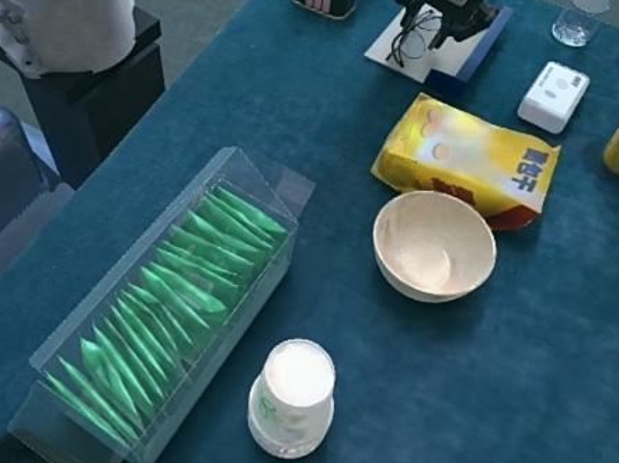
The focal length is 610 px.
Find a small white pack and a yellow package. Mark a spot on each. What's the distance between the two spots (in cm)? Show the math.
Small white pack: pixel (553, 114), depth ~ 72.3 cm
Yellow package: pixel (442, 159), depth ~ 64.3 cm
Offset in the image plane ~ 16.9 cm
Depth offset = 72.3 - 64.3 = 8.0 cm
Total distance = sqrt(offset in the image plane**2 + depth offset**2) = sqrt(16.9**2 + 8.0**2) = 18.7 cm
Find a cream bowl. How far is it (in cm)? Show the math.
Location: (423, 227)
Opposite edges: (373, 246), (495, 246)
Size in the image = 495 - 373 = 122 px
Physical size ~ 11.9 cm
Depth = focal length * physical size / size in the image = 610 * 11.9 / 122 = 59.5 cm
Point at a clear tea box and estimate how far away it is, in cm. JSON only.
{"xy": [138, 348], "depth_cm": 46.0}
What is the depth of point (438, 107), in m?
0.684
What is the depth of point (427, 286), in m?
0.622
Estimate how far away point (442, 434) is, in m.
0.548
